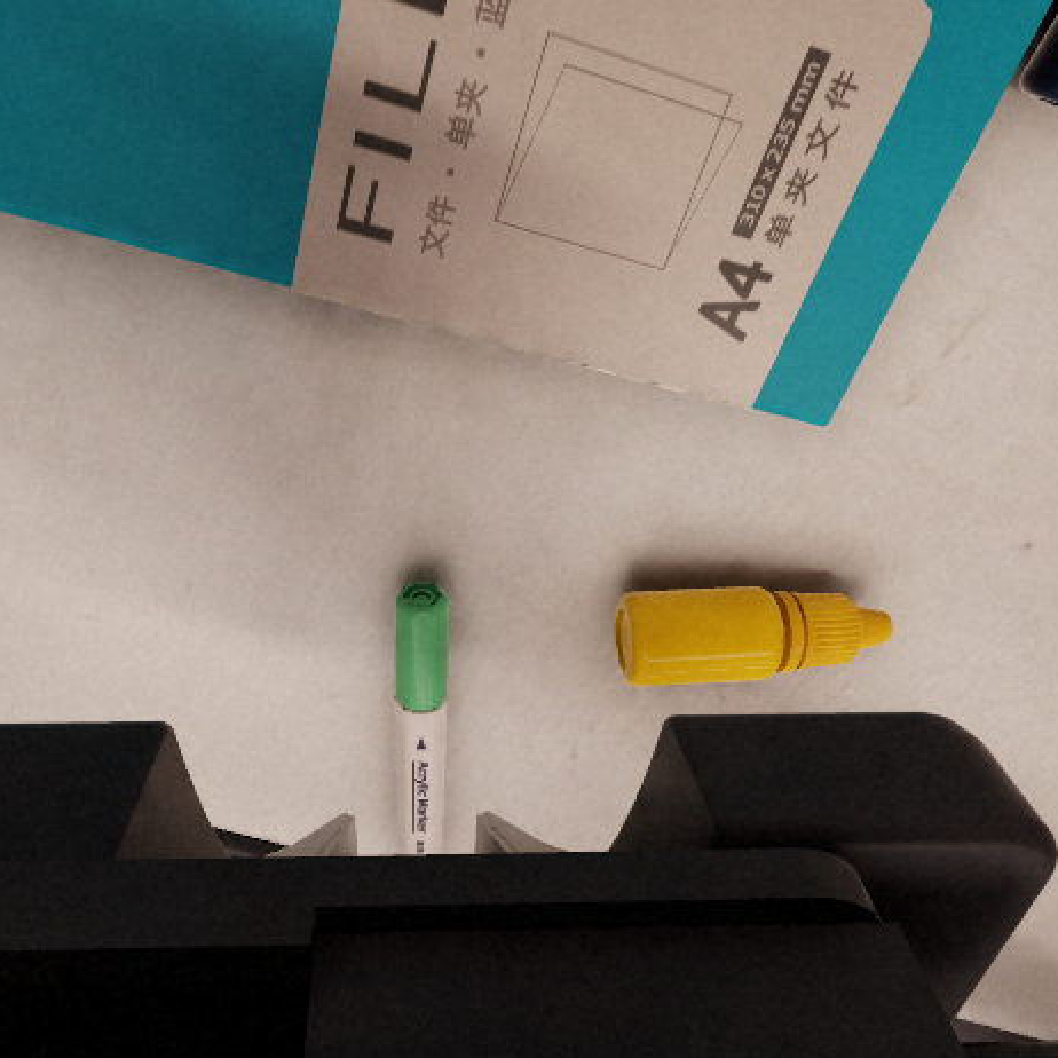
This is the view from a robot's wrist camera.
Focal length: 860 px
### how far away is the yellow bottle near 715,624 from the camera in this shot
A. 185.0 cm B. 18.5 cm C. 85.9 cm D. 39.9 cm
B.

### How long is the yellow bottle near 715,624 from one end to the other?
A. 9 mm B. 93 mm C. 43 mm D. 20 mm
C.

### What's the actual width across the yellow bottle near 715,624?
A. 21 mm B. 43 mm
A.

